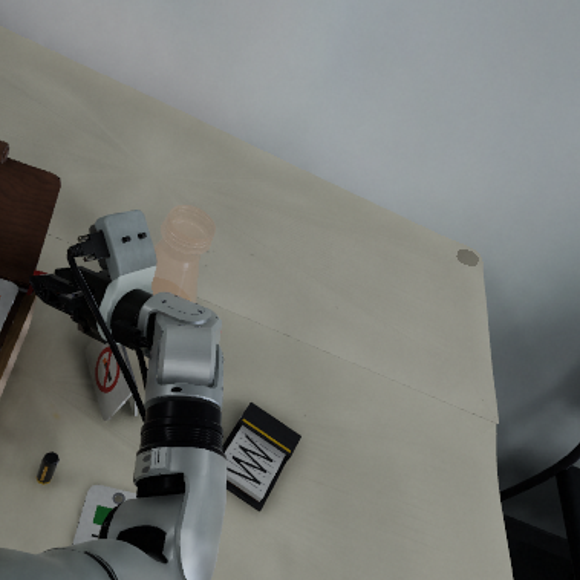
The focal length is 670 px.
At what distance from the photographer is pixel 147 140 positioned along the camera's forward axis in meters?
1.046

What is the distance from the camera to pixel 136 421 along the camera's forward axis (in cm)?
71.8

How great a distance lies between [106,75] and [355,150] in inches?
17.34

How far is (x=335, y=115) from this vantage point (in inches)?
43.64

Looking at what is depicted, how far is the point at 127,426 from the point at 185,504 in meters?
0.275

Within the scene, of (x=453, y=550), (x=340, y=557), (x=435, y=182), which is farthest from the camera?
(x=435, y=182)

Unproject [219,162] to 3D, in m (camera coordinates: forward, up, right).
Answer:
(1.087, 0.208, -0.115)

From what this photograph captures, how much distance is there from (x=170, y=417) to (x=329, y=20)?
0.733m

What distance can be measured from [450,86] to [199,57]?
407 mm

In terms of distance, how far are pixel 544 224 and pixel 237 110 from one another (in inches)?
22.87

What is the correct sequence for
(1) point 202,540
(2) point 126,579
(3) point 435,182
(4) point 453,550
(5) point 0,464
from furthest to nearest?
(3) point 435,182 > (4) point 453,550 > (5) point 0,464 > (1) point 202,540 > (2) point 126,579

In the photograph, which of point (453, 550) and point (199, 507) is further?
point (453, 550)

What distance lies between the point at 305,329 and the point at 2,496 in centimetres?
43.3

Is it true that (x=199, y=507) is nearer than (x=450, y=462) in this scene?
Yes

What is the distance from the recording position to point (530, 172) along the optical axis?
3.696 ft

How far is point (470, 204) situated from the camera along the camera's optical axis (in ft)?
3.891

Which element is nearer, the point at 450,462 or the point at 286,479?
the point at 286,479

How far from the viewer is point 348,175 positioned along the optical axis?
3.879 feet

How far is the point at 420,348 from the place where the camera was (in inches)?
39.08

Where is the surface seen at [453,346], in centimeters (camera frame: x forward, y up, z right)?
(102.9, -8.7, 25.3)

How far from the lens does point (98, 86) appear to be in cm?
108.5

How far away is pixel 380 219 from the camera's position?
117.8cm

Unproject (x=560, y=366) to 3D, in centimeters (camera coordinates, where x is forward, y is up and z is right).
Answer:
(142.1, -16.2, 57.8)
